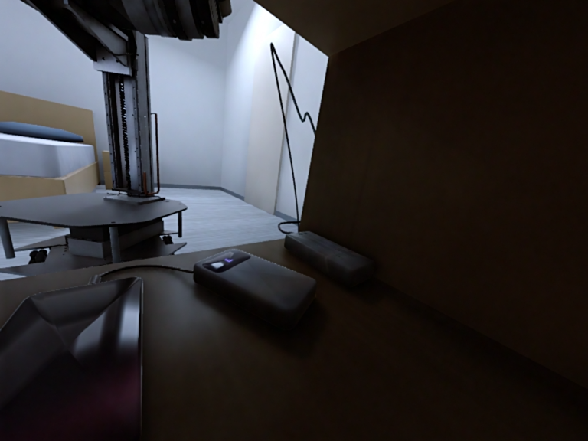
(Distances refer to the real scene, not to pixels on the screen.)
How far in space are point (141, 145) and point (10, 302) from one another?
3.052ft

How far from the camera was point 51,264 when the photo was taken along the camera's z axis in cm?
68.6

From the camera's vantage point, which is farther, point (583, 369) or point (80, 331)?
point (583, 369)

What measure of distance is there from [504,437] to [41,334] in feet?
1.012

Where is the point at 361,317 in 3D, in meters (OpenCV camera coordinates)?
(0.072, 0.104, 0.206)

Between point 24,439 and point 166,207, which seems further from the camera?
point 166,207

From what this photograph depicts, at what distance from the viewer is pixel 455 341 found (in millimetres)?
192

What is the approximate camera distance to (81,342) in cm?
13.0

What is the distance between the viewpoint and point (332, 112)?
342 millimetres

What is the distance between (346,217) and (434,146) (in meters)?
0.153

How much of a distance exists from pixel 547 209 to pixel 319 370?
24.1 cm

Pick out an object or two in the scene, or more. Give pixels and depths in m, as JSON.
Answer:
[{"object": "large power bank", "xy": [308, 243], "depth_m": 0.320}, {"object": "long cable", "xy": [305, 114], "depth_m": 0.414}, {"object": "charger", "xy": [271, 291], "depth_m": 0.192}]

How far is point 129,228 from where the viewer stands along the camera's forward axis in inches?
34.21

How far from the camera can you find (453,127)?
8.56 inches

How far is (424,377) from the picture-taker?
15.0 cm

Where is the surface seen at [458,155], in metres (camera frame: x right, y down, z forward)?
(0.184, -0.072, 0.215)

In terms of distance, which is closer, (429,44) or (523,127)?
(523,127)

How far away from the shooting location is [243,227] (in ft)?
5.898
